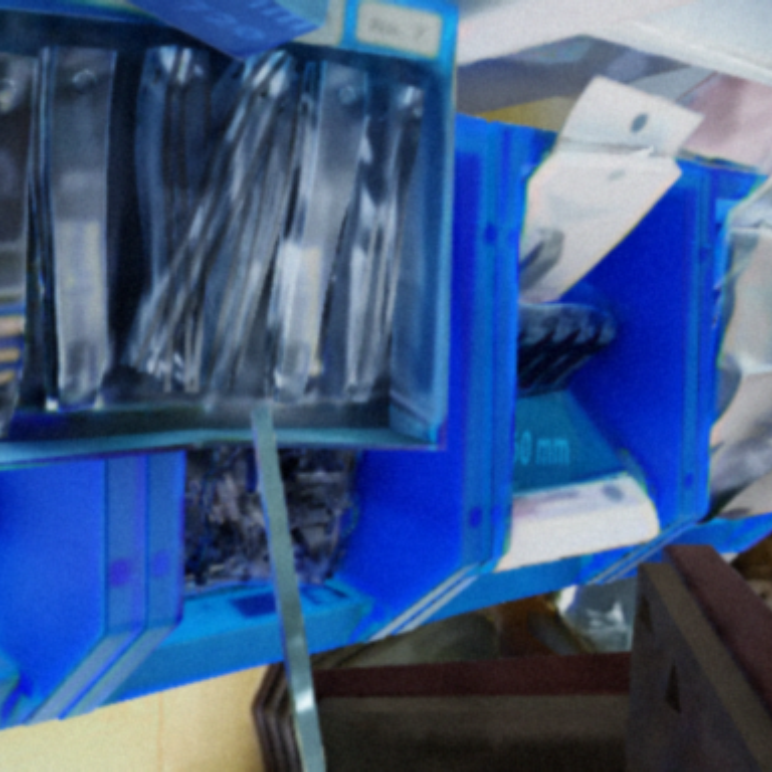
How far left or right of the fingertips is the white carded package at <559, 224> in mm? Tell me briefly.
About 61 mm to the right, I think.

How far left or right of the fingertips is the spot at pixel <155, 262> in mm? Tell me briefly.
About 46 mm to the left, I think.

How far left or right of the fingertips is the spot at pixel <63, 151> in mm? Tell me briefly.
About 60 mm to the left, I think.

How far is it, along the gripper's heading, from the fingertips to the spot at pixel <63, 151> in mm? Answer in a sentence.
It's 144 mm.

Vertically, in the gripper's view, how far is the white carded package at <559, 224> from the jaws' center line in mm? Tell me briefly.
Estimate: 14 mm up.

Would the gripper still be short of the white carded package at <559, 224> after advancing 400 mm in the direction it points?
No.

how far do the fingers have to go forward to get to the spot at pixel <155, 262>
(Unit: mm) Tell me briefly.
Something like 158 mm.

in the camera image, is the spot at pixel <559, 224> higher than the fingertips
Yes.

